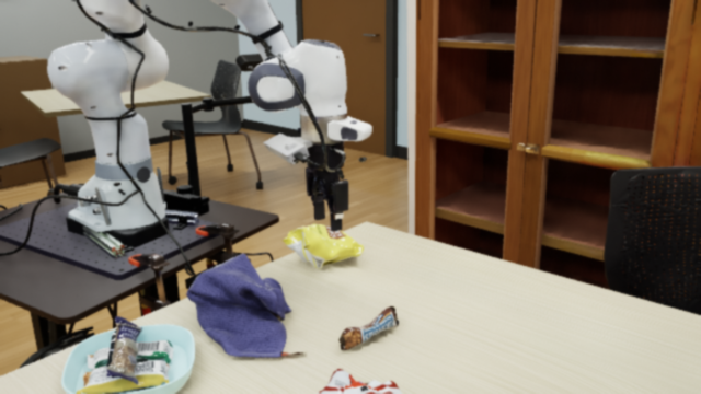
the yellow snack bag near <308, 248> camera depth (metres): 1.25
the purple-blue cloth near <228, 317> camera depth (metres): 1.05
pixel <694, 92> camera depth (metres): 1.62
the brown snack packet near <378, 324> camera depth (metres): 1.03
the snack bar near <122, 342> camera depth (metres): 0.92
